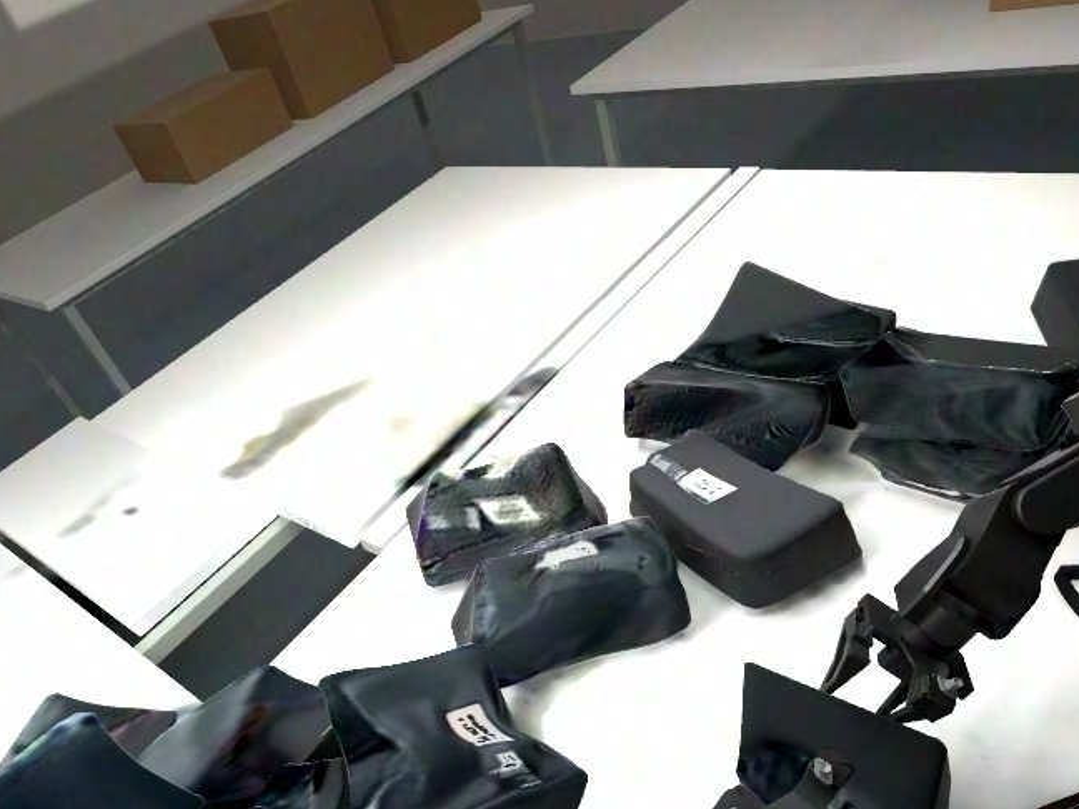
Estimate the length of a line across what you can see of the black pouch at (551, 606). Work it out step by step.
Real span: about 29.8 cm
Endpoints: (453, 635), (677, 569)
Span in the image = sqrt((677 - 453)^2 + (635 - 569)^2) = 234 px
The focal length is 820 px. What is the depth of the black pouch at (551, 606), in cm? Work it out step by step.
Depth = focal length * real span / span in the image = 820 * 29.8 / 234 = 104.4 cm
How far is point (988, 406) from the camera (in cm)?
94.5
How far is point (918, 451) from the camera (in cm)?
103.1
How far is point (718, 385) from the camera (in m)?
1.094
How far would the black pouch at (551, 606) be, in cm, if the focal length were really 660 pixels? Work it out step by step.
Depth = focal length * real span / span in the image = 660 * 29.8 / 234 = 84.1 cm
